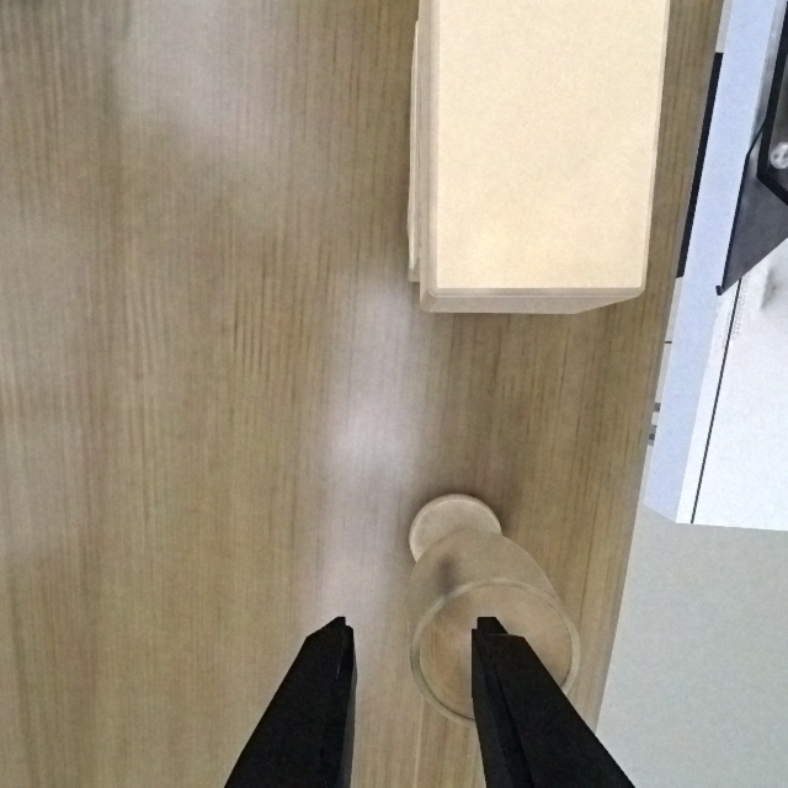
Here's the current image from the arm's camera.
Measured at the fingertips, my distance to the spot at [63, 442] is 0.169 m.
The lateral offset of the spot at [728, 345] from the gripper fingertips is 0.152 m right.
The left/right displacement of the spot at [221, 225] relative to the tool tip is 0.077 m left.
Aligning the fingers with the spot at [728, 345], as seen in the wrist camera, takes a vertical move of 0.088 m up.
Moving straight along its axis, the tool tip reaches the level of the spot at [728, 345] after 0.066 m.
